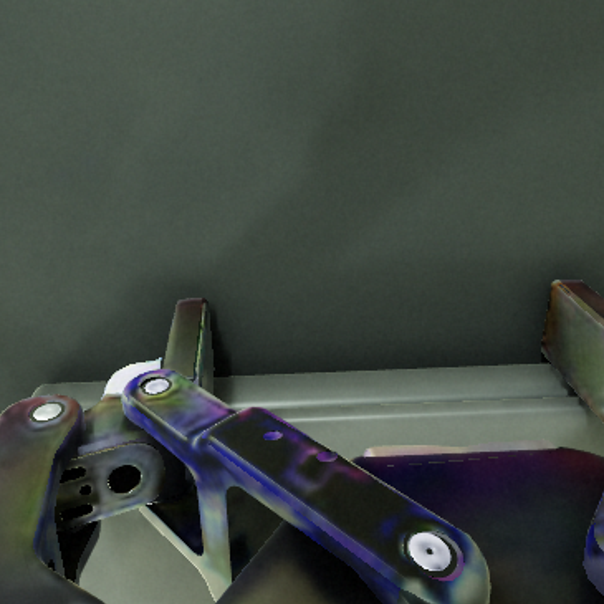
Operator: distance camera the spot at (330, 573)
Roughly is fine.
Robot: 8 centimeters
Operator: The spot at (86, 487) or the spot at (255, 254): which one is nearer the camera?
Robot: The spot at (86, 487)
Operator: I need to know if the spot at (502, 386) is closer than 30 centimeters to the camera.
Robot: Yes
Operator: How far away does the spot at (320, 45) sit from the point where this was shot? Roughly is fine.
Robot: 13 centimeters
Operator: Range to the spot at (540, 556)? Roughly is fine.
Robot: 8 centimeters
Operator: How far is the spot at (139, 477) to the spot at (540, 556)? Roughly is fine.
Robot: 6 centimeters
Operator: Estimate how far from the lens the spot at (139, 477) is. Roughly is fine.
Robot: 11 centimeters
